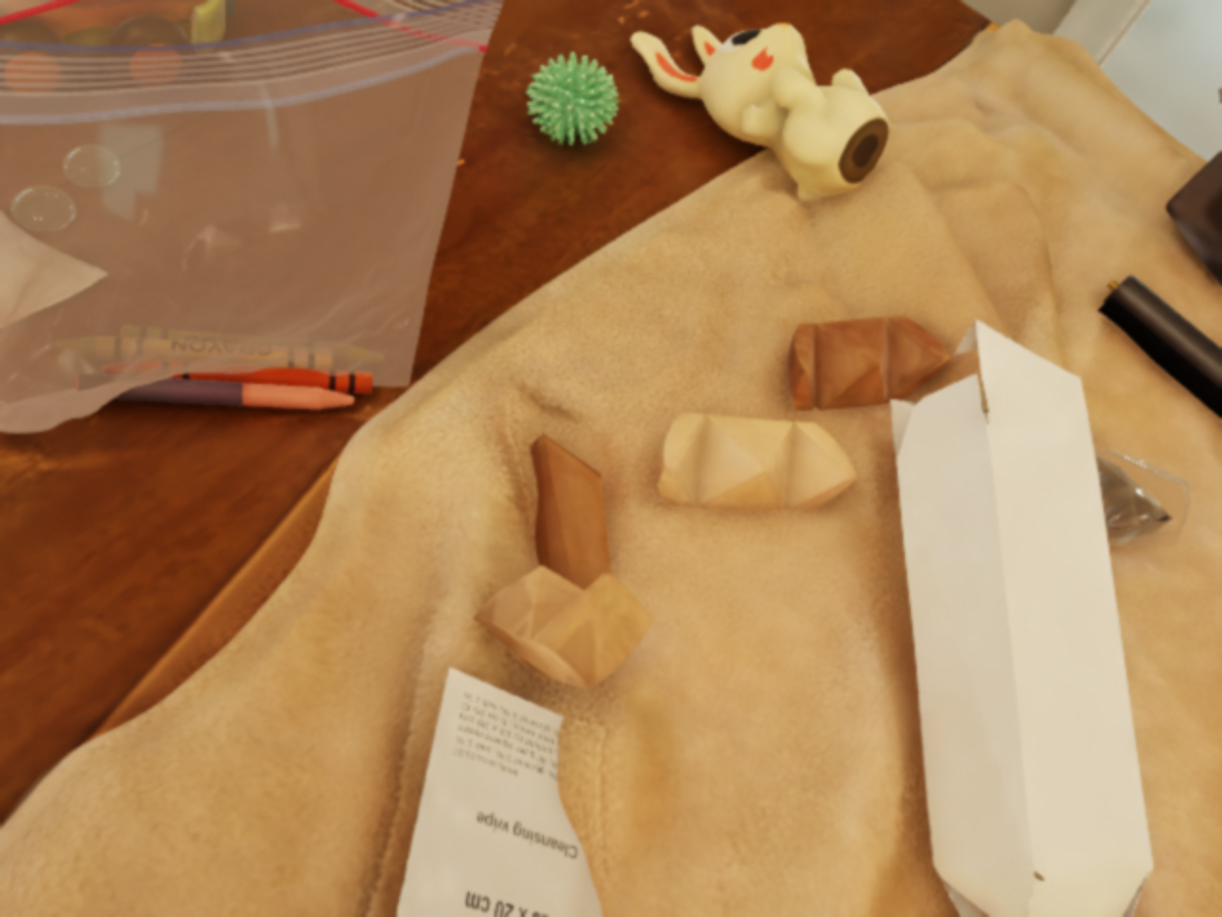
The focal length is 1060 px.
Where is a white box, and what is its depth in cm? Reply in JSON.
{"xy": [1047, 755], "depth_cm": 28.8}
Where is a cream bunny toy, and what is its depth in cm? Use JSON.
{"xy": [789, 107], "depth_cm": 47.1}
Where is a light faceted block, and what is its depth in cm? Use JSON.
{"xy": [703, 449], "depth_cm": 37.1}
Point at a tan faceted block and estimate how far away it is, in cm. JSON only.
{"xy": [575, 640], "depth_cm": 27.7}
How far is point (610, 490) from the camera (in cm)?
36.7
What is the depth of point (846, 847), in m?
0.293
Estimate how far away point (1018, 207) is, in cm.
48.5
